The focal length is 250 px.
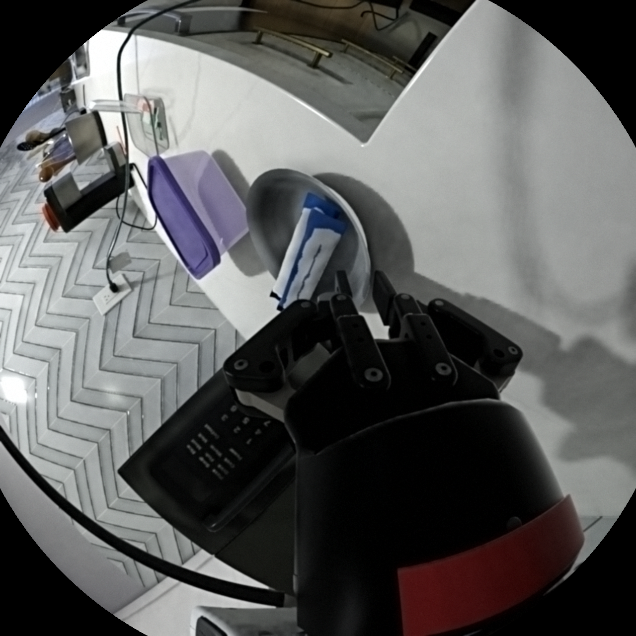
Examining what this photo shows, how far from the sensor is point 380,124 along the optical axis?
114mm

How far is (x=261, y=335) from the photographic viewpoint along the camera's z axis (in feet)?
0.337

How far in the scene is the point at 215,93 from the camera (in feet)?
0.522

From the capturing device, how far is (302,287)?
22.0 cm

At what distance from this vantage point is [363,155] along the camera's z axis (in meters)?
0.136

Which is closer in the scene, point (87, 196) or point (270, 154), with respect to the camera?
point (270, 154)

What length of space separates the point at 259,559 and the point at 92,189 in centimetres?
92.3

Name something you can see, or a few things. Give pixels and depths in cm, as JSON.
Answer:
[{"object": "coffee maker", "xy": [74, 207], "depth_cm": 41.3}, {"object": "metal utensil holder", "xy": [98, 141], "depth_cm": 47.6}, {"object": "packets", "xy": [288, 288], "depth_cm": 22.2}, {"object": "clear plastic container", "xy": [149, 125], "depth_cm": 22.4}]

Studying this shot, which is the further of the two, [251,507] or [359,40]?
[359,40]

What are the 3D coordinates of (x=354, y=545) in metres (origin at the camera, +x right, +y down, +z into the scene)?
(0.006, 0.039, 0.030)

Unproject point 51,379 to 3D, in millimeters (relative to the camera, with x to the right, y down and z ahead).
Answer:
(-804, 186, 422)

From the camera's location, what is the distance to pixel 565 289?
0.311 ft

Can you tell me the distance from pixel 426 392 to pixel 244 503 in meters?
0.217

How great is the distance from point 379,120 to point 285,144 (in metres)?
0.152

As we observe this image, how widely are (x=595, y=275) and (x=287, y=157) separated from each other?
0.233 m

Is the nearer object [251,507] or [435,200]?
[435,200]

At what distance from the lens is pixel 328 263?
233 millimetres

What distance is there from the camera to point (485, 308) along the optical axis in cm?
14.8
